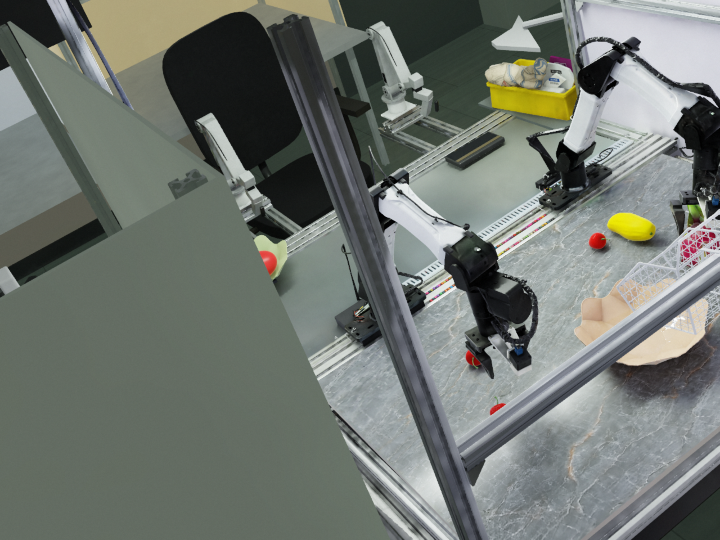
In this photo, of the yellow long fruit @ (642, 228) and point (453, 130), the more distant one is point (453, 130).
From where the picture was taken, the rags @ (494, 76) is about 2.56 m away.
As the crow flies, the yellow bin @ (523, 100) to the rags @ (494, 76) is 0.12 m.
